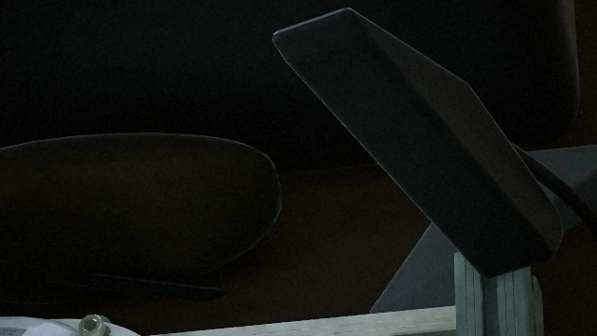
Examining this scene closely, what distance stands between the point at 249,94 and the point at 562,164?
0.550ft

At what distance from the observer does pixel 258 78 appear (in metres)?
1.027

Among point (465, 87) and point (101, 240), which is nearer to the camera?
point (465, 87)

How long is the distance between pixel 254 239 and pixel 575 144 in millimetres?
184

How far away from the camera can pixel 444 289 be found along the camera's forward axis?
1.015 m

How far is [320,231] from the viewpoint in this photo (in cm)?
109.3

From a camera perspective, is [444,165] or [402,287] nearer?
[444,165]

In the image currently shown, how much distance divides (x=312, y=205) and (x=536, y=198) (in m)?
0.170

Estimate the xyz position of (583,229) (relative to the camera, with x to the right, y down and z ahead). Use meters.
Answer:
(0.151, 0.032, 1.054)

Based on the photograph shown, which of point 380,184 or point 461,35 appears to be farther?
point 380,184

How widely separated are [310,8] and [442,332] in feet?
0.568

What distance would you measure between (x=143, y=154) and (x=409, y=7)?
6.08 inches

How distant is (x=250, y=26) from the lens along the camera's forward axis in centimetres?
99.3

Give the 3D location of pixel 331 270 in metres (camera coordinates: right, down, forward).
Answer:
(0.018, 0.055, 1.077)

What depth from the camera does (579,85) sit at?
1.108 meters

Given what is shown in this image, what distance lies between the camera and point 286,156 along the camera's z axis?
1.081 meters

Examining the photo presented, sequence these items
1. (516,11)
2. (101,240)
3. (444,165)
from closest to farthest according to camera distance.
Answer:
(444,165) < (516,11) < (101,240)

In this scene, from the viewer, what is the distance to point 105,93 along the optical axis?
1.041 metres

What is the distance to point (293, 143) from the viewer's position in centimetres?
107.1

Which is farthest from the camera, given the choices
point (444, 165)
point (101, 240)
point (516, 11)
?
point (101, 240)

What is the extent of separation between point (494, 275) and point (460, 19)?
12.8cm

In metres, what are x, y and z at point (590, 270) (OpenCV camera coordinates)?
(0.153, 0.053, 1.038)

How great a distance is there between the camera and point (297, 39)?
834mm
